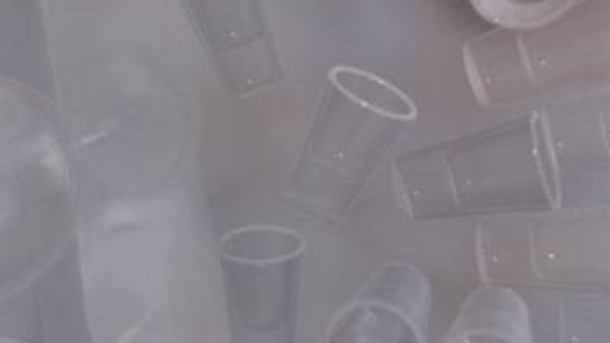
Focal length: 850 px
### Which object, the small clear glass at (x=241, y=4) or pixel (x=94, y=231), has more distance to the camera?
pixel (x=94, y=231)

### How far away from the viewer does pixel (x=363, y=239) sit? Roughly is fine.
around 33 cm

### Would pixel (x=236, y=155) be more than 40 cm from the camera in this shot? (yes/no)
no

